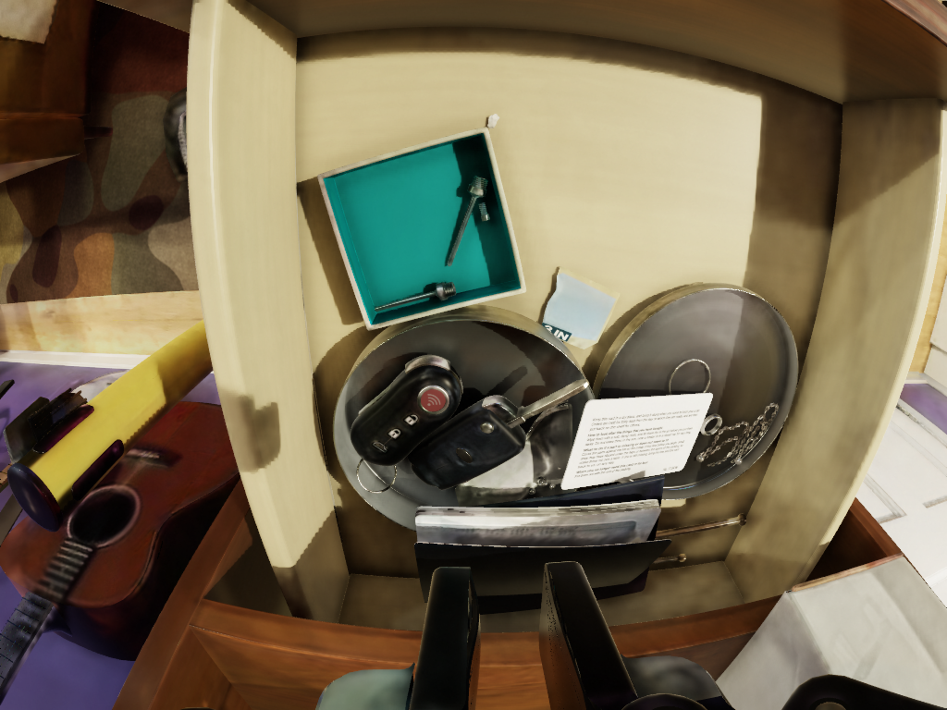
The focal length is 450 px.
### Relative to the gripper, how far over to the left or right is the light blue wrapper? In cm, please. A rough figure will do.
5 cm to the right

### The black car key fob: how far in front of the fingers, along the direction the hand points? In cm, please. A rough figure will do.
13 cm

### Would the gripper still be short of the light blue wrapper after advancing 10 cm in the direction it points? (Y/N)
Y

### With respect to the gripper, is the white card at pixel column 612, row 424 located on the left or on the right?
right

